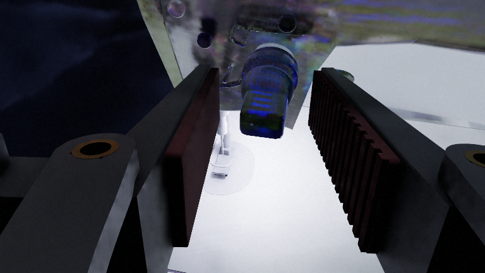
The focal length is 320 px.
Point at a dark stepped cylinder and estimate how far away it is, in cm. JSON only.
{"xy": [268, 108], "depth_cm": 11.7}
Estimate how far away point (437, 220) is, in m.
0.04
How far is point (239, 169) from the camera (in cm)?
27.1
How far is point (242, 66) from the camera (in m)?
0.16
